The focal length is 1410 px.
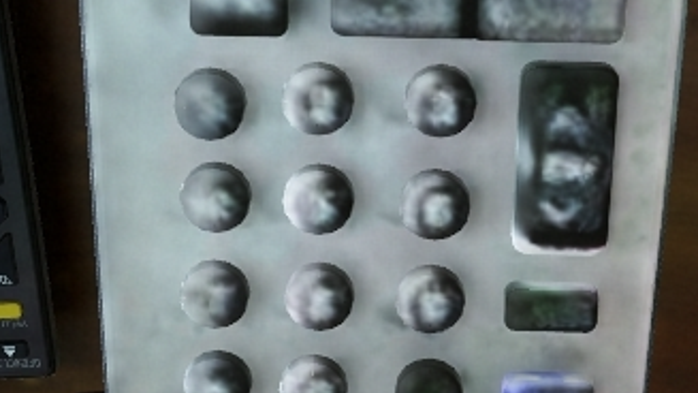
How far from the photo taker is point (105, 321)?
4.89 inches

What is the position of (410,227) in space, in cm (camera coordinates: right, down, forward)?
(0.5, 0.3, 11.8)

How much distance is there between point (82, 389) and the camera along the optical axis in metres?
0.32

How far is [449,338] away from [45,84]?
0.623ft

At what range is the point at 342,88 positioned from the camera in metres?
0.11

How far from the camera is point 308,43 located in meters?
0.12

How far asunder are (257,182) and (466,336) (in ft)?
0.07

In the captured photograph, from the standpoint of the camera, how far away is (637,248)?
0.12 metres

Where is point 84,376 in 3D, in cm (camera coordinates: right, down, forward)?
(-6.0, 4.1, 32.0)

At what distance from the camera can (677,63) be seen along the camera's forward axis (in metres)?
0.12

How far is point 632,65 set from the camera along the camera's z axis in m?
0.11

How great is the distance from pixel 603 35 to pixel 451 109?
0.044ft

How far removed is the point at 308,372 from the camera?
123mm

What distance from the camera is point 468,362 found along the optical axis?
4.86 inches

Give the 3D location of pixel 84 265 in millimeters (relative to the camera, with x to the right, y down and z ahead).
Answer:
(-58, 15, 310)
